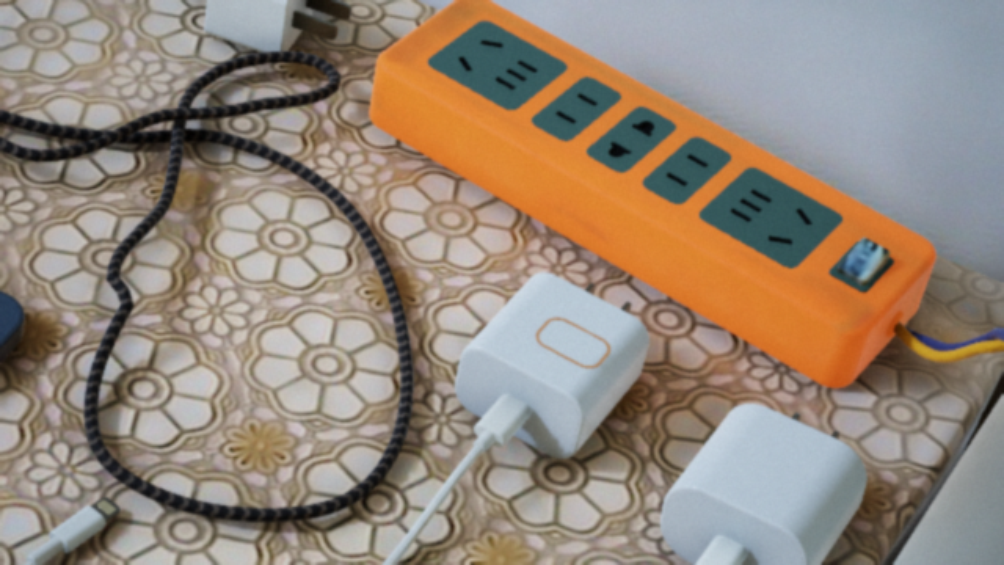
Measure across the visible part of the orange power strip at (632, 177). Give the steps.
True span ≈ 19.0 cm
Edges: (392, 44), (897, 324)
Apparent span = √((897 − 392)² + (324 − 44)²) = 577 px
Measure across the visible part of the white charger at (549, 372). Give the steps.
True span ≈ 4.3 cm
Edges: (489, 322), (603, 417)
Apparent span = √((603 − 489)² + (417 − 322)²) = 148 px
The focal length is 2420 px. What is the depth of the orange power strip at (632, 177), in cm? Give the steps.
Distance = focal length × true span / apparent span = 2420 × 19.0 / 577 = 79.7 cm
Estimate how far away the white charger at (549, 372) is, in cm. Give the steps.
Distance = focal length × true span / apparent span = 2420 × 4.3 / 148 = 70.3 cm
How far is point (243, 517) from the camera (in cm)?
66.9
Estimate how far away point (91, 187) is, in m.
0.76
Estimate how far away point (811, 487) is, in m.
0.67
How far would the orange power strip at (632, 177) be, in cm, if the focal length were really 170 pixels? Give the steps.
Distance = focal length × true span / apparent span = 170 × 19.0 / 577 = 5.6 cm
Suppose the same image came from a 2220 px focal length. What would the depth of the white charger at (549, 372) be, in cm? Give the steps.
Distance = focal length × true span / apparent span = 2220 × 4.3 / 148 = 64.5 cm
